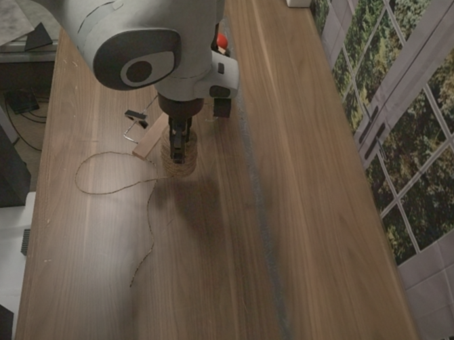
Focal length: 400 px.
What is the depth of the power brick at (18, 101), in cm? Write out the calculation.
True size ≈ 13.2 cm
Edges: (8, 104), (35, 97)
Size in the image = sqrt((35 - 8)^2 + (104 - 97)^2) = 28 px
Depth = focal length * true size / size in the image = 400 * 13.2 / 28 = 188.6 cm
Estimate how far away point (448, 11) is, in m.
0.62
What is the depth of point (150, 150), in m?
0.76
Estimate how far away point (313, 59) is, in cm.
110.4
